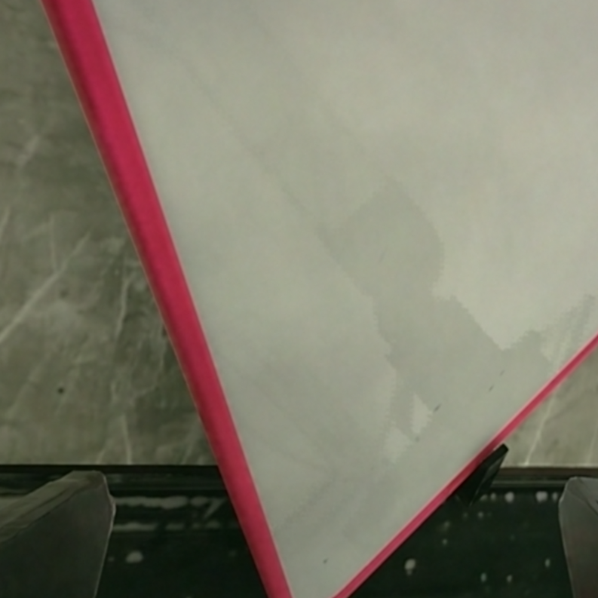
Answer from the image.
what is distance of the surface at (432, 413) to the camera
Measure in cm. Roughly is fine. Leave out the unit.
=> 27
Depth reading at the surface at (451, 212), in cm? Roughly is fine. Leave out the unit.
=> 22
how far the surface at (271, 54) from the surface at (384, 591)
Measure in cm. Roughly is fine. Leave out the unit.
=> 24
How far would I have to move to get from the surface at (432, 413) to the surface at (28, 525) in a straight line, in cm? Roughly is fine. Leave out the unit.
=> 17
Give the depth of the surface at (271, 54) relative to the camera. Measure in cm. Roughly is fine. Leave out the unit.
=> 15
Measure the surface at (451, 212) to the surface at (280, 584), straight line. Measure in cm. Roughly is fine. Leave out the unit.
=> 12
Need depth of the surface at (384, 591) from the camera. Measure in cm. Roughly is fine. Leave out the unit.
=> 33
The surface at (181, 328) is how far from the camera, in cm? Roughly is fine. Leave out the unit.
=> 17
